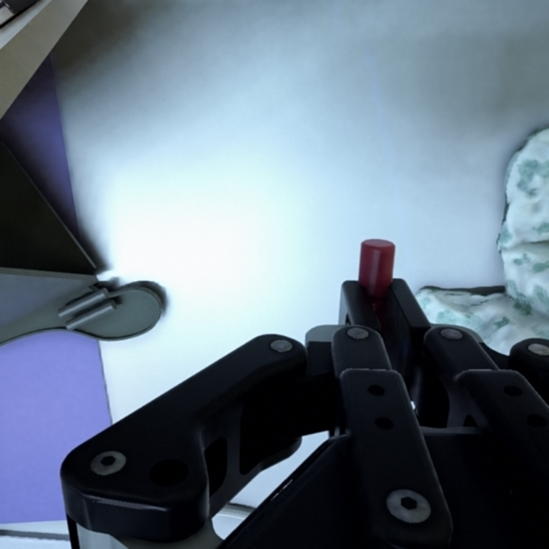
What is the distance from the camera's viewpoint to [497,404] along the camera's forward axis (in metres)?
0.094

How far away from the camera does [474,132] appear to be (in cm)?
31.1

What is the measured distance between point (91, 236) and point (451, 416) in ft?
0.905

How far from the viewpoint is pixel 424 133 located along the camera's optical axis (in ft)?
1.024

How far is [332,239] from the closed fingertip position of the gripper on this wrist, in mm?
163

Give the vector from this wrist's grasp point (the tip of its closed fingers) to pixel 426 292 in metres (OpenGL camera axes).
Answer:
(0.064, -0.001, -0.162)

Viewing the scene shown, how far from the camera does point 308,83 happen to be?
1.000ft

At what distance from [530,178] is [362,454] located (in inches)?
10.67

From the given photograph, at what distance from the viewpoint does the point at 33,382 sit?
1.202 ft

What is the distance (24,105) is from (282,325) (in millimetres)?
201

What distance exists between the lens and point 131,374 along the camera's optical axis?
0.366 meters

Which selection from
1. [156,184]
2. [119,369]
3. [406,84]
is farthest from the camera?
[119,369]

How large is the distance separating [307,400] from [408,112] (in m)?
0.234

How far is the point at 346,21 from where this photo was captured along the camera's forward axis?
29.4 centimetres

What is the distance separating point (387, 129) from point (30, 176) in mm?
212

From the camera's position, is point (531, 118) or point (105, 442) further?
point (531, 118)

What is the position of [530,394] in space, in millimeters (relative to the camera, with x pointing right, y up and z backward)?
(46, -22, -97)

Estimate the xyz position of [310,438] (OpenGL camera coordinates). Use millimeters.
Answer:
(25, -115, -379)

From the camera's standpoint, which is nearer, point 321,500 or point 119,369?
point 321,500

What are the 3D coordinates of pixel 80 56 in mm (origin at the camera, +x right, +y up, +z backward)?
(-109, 122, -302)

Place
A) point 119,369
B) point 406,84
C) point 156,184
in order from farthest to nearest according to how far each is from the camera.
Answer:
1. point 119,369
2. point 156,184
3. point 406,84

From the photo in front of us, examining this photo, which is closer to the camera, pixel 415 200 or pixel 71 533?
pixel 71 533

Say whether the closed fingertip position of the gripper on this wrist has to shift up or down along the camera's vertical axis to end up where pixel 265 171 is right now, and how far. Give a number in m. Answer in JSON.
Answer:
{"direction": "up", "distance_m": 0.072}

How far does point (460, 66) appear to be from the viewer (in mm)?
300

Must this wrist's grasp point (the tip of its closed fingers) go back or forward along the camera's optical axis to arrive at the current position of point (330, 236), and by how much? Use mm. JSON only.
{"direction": "forward", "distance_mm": 159}

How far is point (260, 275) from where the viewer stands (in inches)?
13.45

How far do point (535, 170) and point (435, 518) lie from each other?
0.278m
